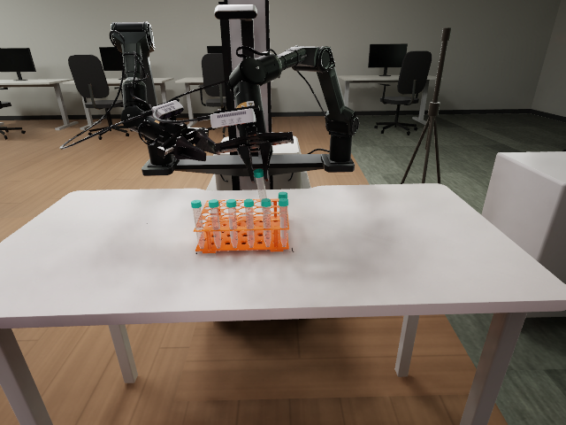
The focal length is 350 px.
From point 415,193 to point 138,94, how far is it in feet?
2.70

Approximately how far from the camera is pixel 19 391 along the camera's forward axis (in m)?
0.76

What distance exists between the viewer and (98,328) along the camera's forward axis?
1.61m

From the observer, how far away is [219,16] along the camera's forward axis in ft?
3.34

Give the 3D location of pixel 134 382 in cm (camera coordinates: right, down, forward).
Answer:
(-56.7, 64.8, 134.8)

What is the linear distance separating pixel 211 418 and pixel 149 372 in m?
0.34

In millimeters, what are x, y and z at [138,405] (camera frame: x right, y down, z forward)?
(-519, 694, 1263)

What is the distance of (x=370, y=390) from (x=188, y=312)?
0.99 metres

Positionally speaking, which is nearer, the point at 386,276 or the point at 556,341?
the point at 386,276

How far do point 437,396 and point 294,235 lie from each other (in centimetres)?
93.1

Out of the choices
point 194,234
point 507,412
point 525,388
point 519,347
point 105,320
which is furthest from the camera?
point 519,347

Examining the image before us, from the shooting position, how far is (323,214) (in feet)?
3.10

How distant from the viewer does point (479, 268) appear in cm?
70.7

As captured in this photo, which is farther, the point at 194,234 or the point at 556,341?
the point at 556,341

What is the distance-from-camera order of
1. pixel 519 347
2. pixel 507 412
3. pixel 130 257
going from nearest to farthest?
pixel 130 257
pixel 507 412
pixel 519 347

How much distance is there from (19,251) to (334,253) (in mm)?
701

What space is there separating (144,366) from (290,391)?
600 millimetres

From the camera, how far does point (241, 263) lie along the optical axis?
2.404 feet

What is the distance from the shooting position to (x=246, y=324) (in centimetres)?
162.9

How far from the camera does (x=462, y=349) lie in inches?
58.37

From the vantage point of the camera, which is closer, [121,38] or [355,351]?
[121,38]

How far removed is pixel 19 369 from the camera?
2.479 ft

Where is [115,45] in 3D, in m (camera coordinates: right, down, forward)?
(-0.450, -0.447, 0.945)
